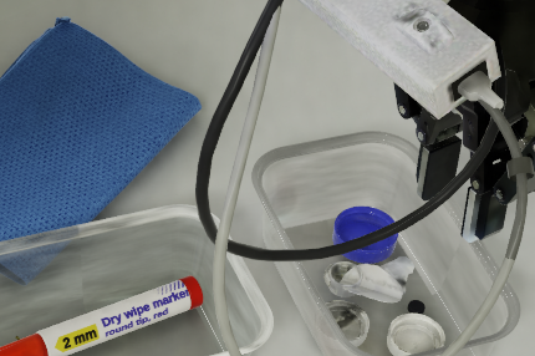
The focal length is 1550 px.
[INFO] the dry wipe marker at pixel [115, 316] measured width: 0.7 inches
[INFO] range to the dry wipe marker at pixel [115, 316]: 34.3 inches
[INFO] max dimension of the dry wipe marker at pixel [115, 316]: 3.9 inches
